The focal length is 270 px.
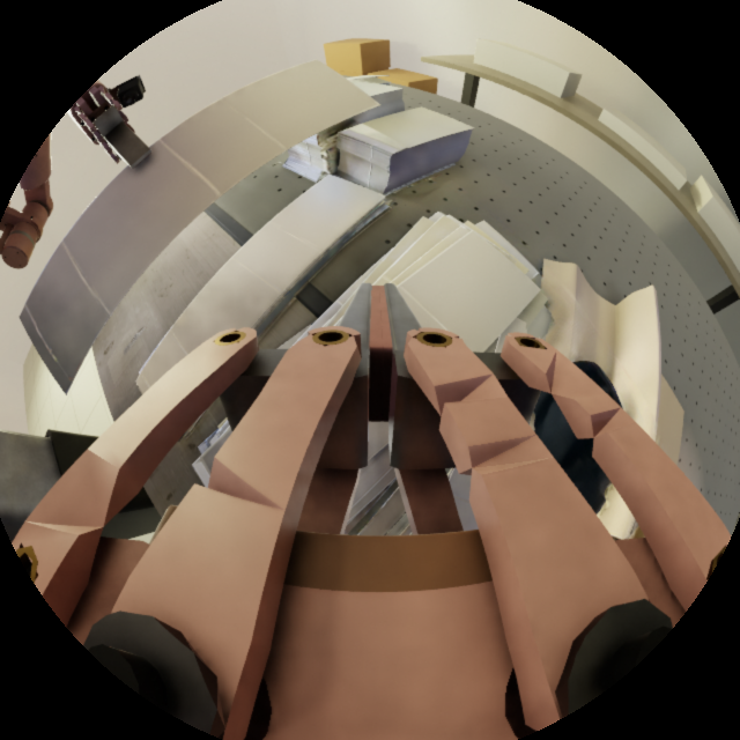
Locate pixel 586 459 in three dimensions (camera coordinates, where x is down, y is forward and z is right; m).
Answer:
(0.081, 0.185, 0.197)

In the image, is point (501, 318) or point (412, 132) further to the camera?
point (412, 132)

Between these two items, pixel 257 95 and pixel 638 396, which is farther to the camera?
pixel 638 396

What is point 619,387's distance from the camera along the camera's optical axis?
0.210 meters

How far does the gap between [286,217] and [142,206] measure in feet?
0.624

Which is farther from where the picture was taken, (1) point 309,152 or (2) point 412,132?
(1) point 309,152

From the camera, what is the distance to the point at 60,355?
0.113 metres

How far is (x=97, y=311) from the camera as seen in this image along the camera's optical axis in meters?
0.124

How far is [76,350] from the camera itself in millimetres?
119

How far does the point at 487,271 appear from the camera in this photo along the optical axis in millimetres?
243

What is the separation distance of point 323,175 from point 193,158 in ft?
0.769

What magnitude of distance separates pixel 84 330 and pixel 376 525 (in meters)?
0.289

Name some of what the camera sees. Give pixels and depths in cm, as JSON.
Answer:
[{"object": "grey sheet", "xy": [288, 254], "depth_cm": 27.6}, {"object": "thin rectangular sheet", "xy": [392, 272], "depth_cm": 25.2}]

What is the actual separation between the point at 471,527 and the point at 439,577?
0.225 metres

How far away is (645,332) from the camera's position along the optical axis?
18.6 centimetres

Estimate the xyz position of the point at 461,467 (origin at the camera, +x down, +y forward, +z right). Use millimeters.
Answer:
(10, 25, 9)

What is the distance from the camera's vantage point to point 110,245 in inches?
4.77

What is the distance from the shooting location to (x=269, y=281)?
26.8 cm
